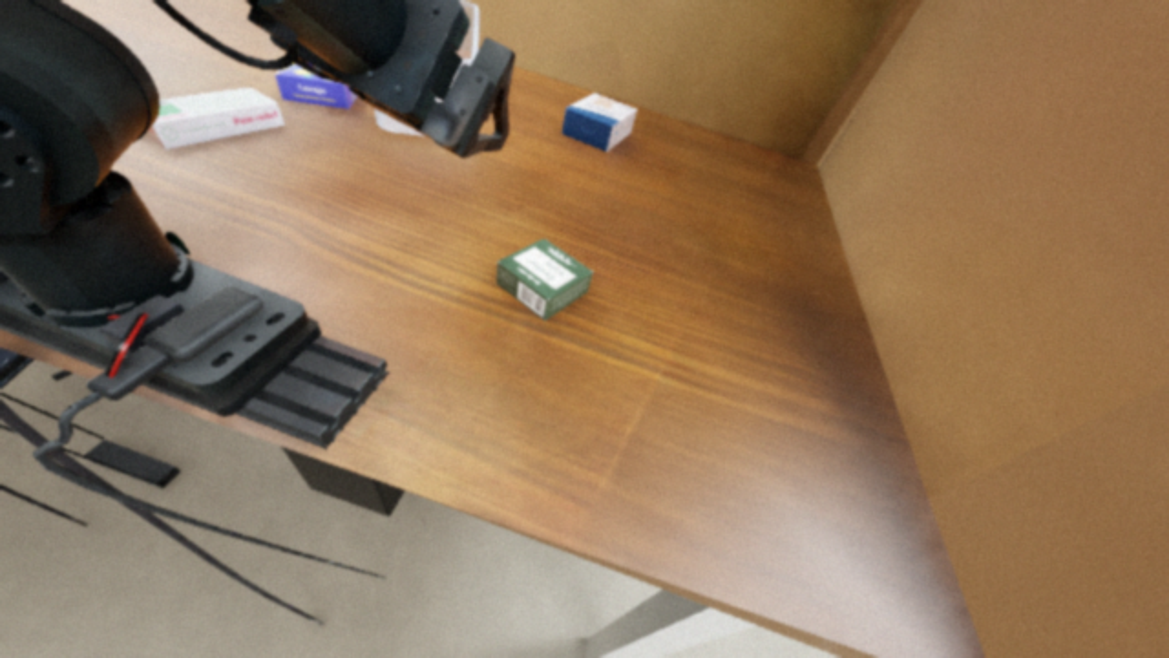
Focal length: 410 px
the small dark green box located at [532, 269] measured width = 6.9 cm
